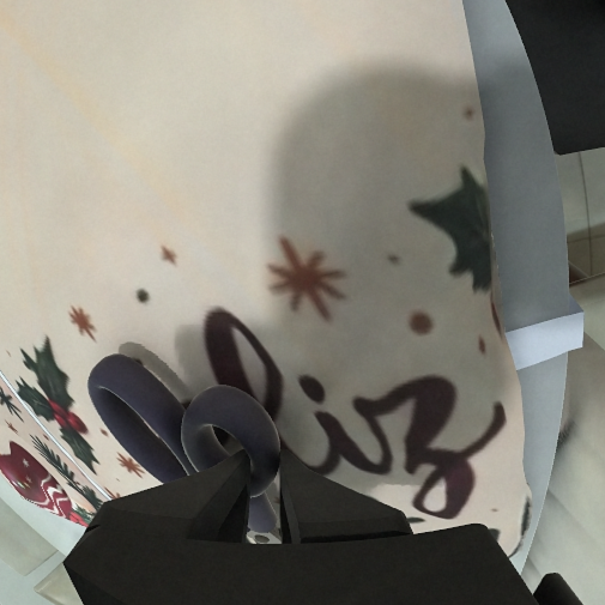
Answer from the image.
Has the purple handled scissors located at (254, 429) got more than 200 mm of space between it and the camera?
no

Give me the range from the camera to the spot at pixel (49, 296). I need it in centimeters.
The camera is 13.3 cm from the spot at pixel (49, 296).

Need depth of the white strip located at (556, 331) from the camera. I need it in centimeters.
Depth: 9.2 cm.

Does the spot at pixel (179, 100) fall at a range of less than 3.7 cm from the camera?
no

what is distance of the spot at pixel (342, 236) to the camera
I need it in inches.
Looks like 3.7 in.

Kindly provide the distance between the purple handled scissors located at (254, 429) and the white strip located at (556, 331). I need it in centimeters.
9.9 cm

